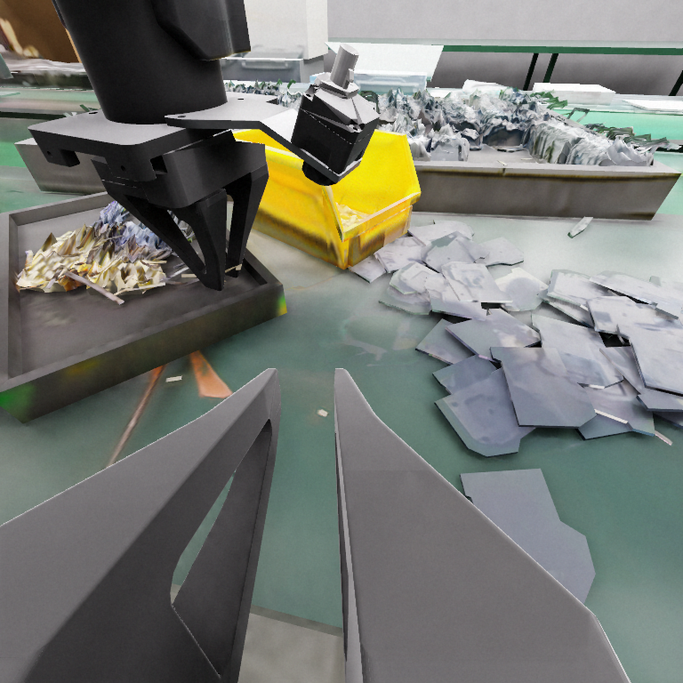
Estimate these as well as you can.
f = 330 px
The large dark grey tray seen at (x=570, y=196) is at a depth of 0.320m.
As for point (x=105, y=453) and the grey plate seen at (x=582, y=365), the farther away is the grey plate seen at (x=582, y=365).
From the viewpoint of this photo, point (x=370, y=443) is 0.053m away.
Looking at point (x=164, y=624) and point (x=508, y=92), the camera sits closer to point (x=164, y=624).
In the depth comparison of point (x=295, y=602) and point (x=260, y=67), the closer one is point (x=295, y=602).
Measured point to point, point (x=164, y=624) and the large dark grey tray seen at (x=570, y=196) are 0.408m apart.
